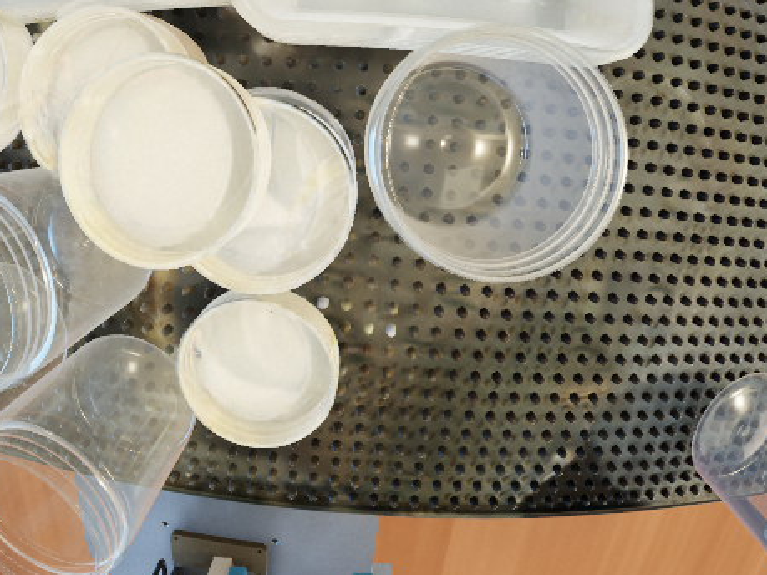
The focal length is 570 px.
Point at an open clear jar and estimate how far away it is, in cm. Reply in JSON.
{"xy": [443, 134], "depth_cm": 20.5}
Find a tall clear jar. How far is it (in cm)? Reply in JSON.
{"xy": [79, 505], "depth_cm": 13.2}
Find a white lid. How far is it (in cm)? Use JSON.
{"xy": [251, 378], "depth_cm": 22.3}
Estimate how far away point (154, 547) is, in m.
0.879
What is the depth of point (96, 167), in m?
0.169
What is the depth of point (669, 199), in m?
0.217
